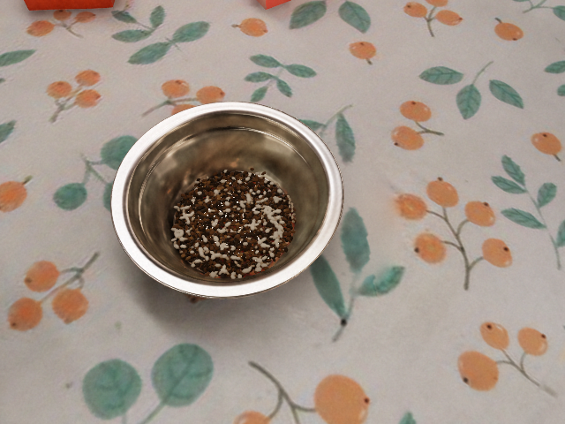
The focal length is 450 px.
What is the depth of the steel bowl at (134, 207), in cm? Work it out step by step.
Real size ≈ 13.4 cm
Edge pixels: (110, 200), (344, 200)
Size in the image = 344 - 110 = 234 px
Distance = focal length * real size / size in the image = 450 * 13.4 / 234 = 25.8 cm
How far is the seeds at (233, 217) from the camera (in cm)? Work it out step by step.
Real size ≈ 1.5 cm
Edge pixels: (226, 227), (239, 210)
Size in the image = sqrt((239 - 226)^2 + (227 - 210)^2) = 21 px
Distance = focal length * real size / size in the image = 450 * 1.5 / 21 = 32.1 cm
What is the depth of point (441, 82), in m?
0.370
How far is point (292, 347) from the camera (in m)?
0.261
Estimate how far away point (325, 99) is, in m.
0.359
